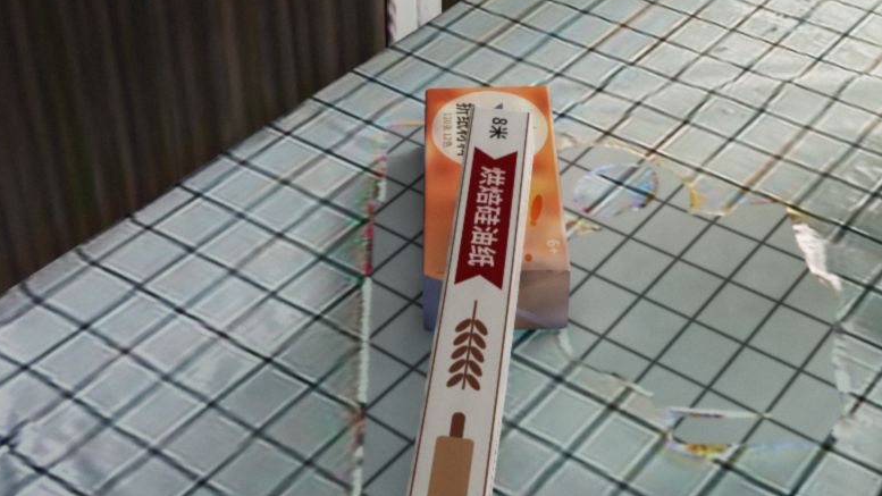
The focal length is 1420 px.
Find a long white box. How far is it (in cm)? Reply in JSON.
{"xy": [486, 251], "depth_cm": 83.8}
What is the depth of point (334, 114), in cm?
110.6
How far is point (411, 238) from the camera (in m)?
0.98
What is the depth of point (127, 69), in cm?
111.7
